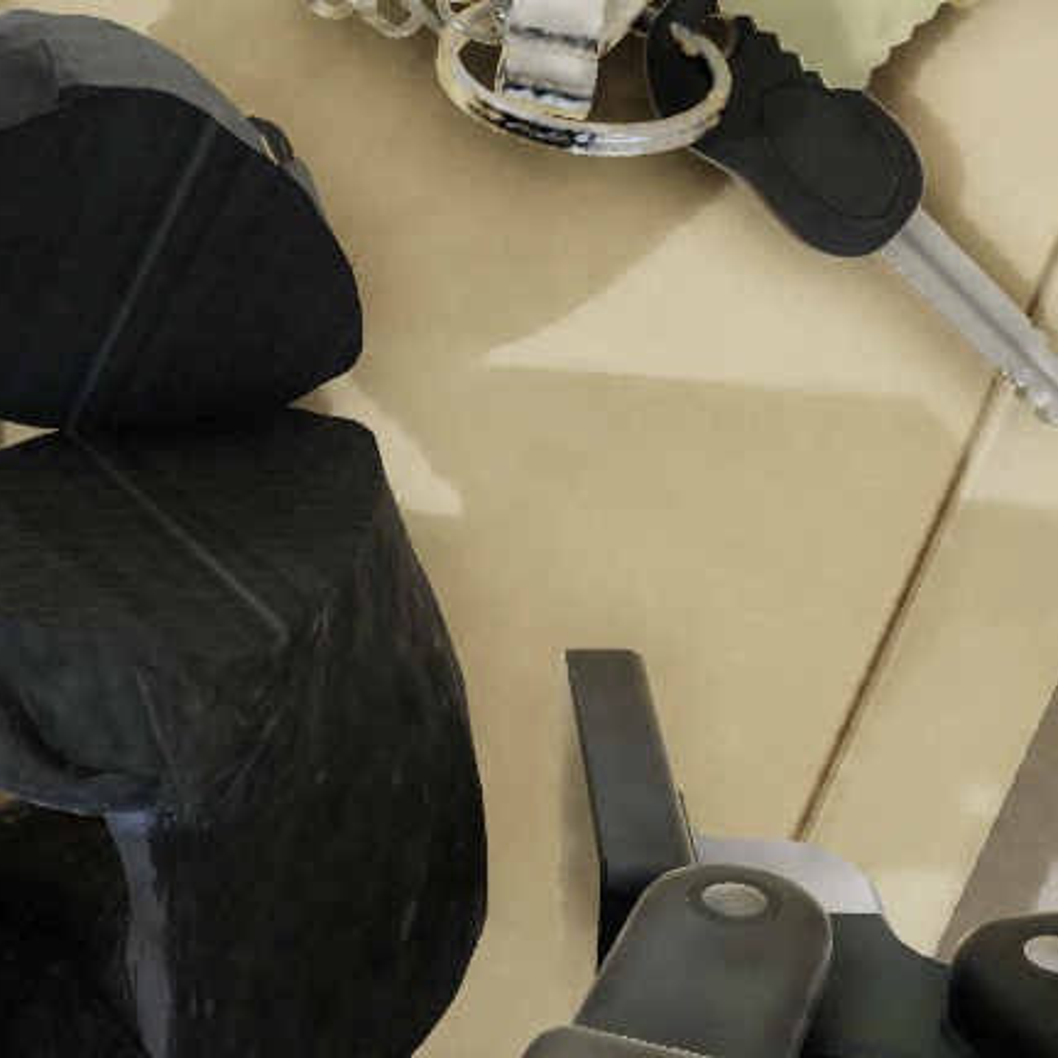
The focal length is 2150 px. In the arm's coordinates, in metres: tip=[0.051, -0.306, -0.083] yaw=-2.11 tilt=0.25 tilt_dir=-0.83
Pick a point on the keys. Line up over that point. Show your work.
Keys: pixel (757, 111)
Going straight down, the gripper lands at: (221, 702)
Offset right in the image: about 0.053 m
Offset up in the image: about 0.054 m
Image right, in the arm's axes = (cos(yaw), sin(yaw)) = (cos(-2.11), sin(-2.11)) = (-0.513, -0.858)
Image up, in the arm's axes = (-sin(yaw), cos(yaw)) = (0.858, -0.513)
Move = offset right * image right + offset up * image up = 0.053 * (-0.513, -0.858) + 0.054 * (0.858, -0.513) = (0.019, -0.073) m
Target = tip + move = (0.051, -0.306) + (0.019, -0.073) = (0.070, -0.379) m
Length of the move = sqrt(0.019^2 + (-0.073)^2) = 0.075 m
Lined up before moving (within 0.02 m)? 0.075 >= 0.02, so no
